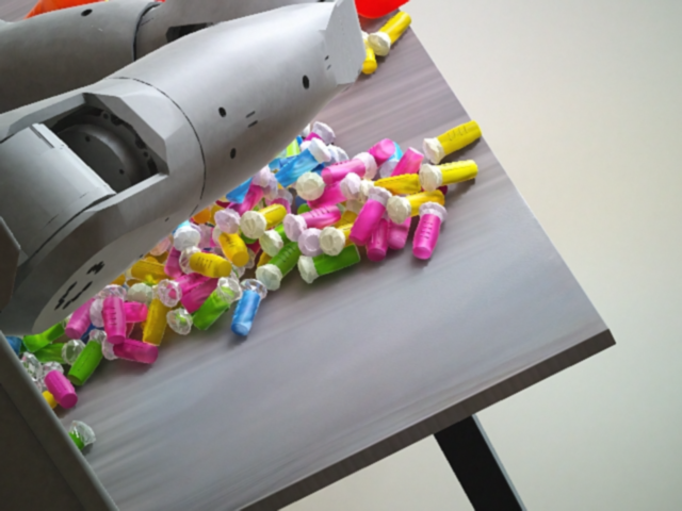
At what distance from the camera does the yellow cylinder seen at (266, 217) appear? ~2.37 meters.
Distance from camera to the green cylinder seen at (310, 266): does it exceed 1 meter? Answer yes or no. Yes.
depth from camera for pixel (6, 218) ~1.61 meters.
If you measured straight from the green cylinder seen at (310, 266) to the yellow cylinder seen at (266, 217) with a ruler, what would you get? ~0.07 meters.
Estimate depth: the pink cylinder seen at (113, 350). ~2.37 meters.
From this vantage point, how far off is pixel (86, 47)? ~2.06 meters.
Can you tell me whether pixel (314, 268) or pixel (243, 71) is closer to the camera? Pixel (243, 71).
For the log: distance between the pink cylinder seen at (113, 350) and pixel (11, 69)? ~0.37 meters.
